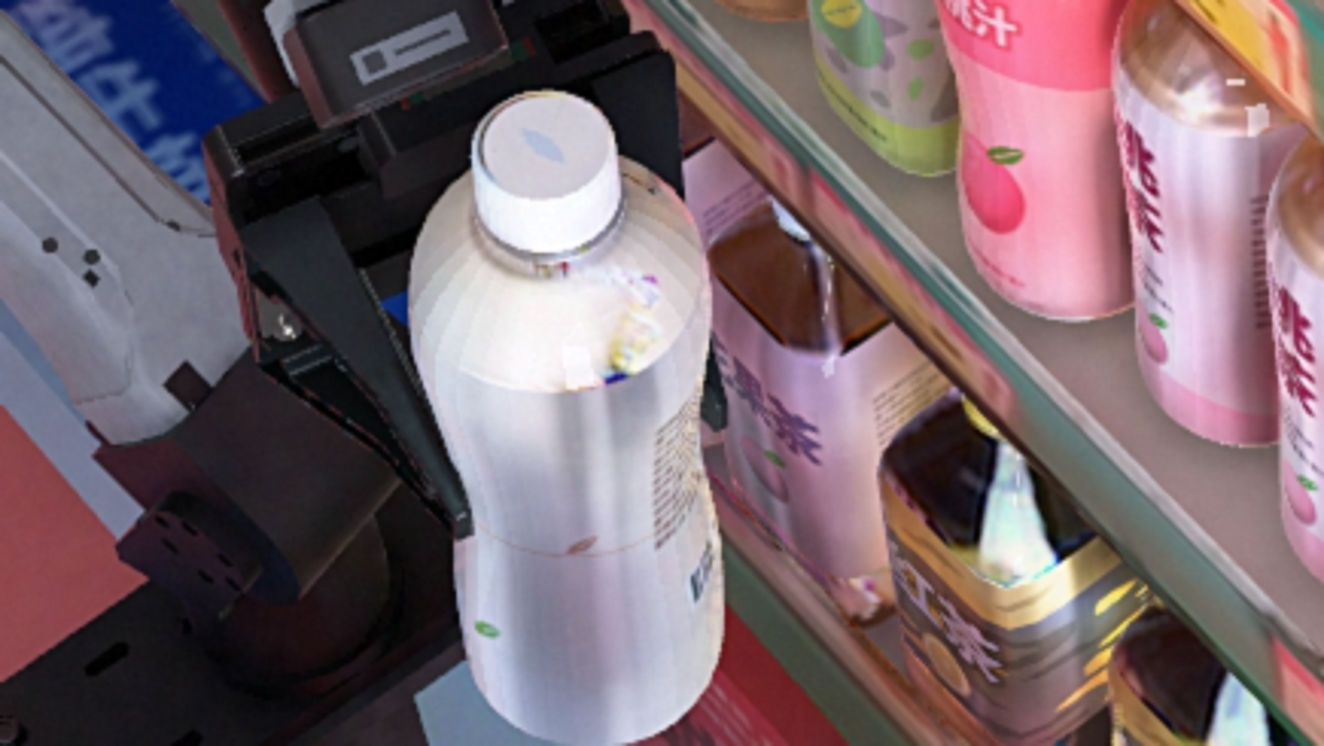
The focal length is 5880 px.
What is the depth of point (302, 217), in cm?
132.1
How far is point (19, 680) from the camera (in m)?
1.781
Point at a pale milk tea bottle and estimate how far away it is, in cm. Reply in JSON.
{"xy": [558, 598], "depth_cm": 134.1}
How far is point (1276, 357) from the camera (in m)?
1.561
